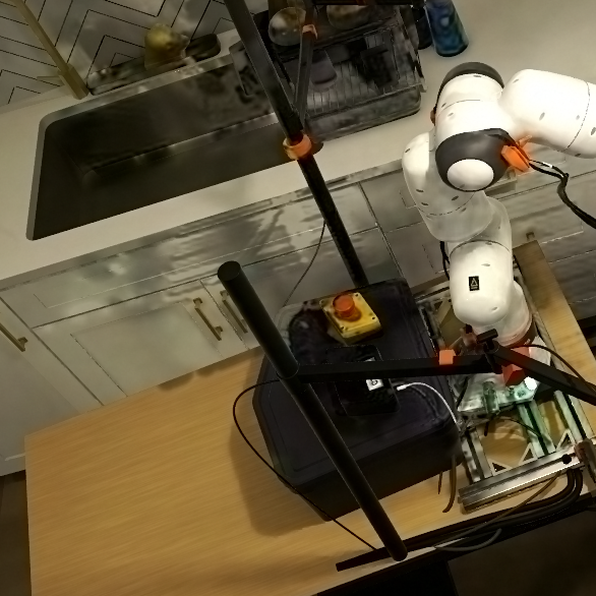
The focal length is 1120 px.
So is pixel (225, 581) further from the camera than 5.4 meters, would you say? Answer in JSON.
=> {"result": false}
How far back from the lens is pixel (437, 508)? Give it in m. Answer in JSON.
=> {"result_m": 2.11}
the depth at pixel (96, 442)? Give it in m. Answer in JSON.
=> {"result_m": 2.47}
